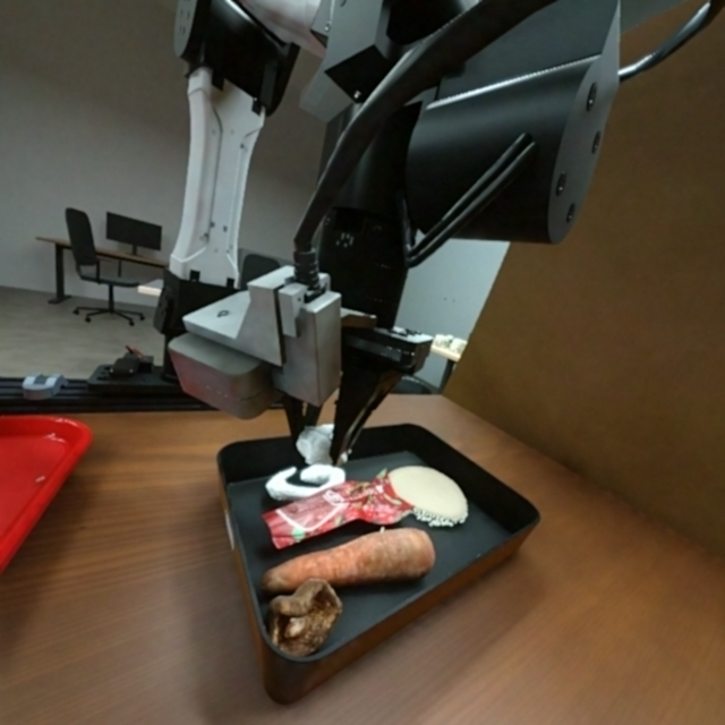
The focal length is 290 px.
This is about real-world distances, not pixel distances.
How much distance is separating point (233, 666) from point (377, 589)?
0.321 feet

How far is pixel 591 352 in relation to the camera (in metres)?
0.471

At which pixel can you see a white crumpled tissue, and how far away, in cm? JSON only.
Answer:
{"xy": [318, 452], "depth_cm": 18.9}

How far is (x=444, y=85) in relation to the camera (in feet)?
0.398

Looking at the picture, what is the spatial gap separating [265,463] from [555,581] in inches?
11.38

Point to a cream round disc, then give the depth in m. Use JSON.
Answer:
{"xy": [451, 502], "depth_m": 0.311}

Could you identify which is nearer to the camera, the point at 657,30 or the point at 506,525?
the point at 506,525

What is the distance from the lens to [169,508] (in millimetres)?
238

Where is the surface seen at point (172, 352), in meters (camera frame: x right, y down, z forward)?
(-0.071, -0.004, 0.108)

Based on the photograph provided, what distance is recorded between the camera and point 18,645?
143mm

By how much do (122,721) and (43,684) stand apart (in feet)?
0.140

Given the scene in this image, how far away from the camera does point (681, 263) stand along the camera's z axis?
394 mm

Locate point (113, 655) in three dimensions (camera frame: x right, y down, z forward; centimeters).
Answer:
(-12.8, 15.1, 14.7)

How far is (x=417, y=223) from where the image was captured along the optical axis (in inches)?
5.43

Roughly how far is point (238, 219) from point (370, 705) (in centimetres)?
41.8

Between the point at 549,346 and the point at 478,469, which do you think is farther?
the point at 549,346

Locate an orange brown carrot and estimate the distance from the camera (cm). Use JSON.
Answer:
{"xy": [357, 556], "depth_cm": 20.2}

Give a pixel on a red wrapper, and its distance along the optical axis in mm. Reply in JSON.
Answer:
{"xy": [380, 494], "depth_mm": 279}

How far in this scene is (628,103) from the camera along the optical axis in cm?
46.2

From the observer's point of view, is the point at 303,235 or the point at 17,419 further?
the point at 17,419

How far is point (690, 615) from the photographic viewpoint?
0.253 meters
